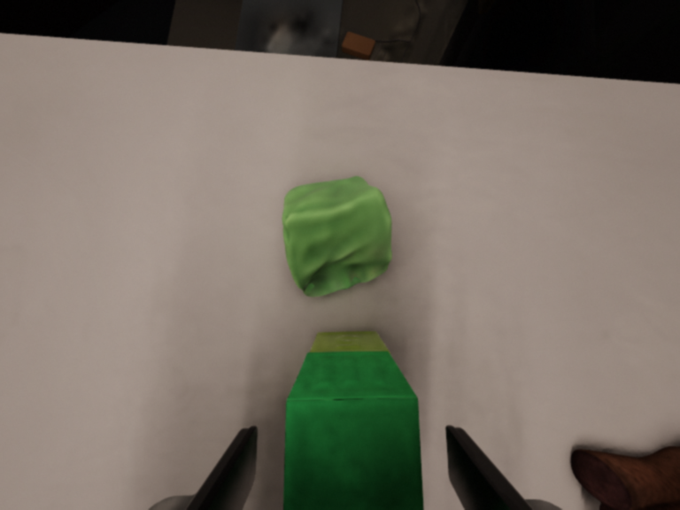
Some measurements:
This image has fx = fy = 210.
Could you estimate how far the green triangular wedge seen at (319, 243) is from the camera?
16.0 cm.
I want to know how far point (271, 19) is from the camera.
104.3 cm.
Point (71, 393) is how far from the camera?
18.6 cm.
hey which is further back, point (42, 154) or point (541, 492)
Point (42, 154).
